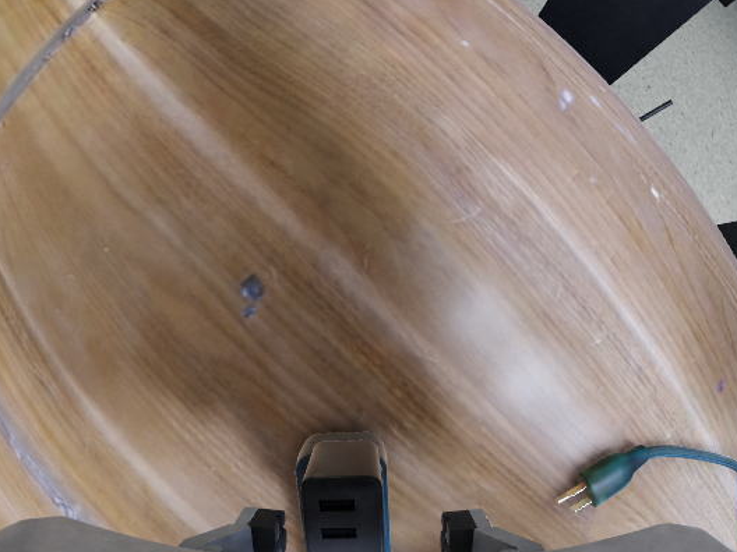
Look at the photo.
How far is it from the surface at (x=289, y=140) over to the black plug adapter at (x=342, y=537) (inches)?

Estimated: 7.8 in.

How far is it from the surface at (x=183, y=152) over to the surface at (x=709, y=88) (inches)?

Estimated: 74.3 in.

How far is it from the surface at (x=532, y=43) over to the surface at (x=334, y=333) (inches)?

Estimated: 8.8 in.

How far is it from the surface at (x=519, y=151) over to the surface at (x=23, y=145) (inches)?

Estimated: 13.6 in.

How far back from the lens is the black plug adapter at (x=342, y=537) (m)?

About 0.130 m.

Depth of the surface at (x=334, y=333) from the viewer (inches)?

I'd say 8.5 in.

